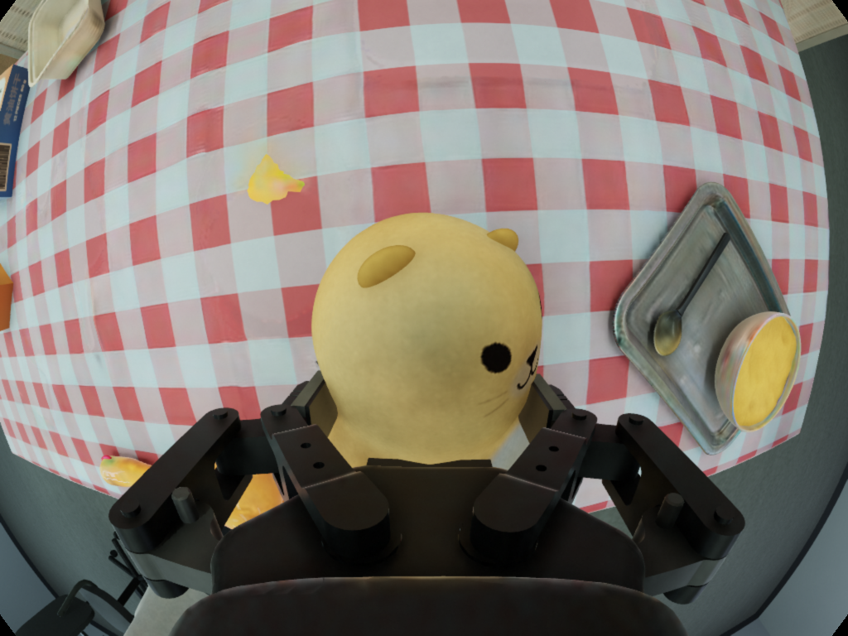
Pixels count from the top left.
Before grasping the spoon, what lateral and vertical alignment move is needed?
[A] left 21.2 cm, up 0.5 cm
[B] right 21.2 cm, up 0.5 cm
[B]
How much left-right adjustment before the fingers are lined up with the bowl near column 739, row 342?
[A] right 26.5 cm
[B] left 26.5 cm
[A]
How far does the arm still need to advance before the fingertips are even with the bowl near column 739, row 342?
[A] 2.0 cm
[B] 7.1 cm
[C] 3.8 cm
[B]
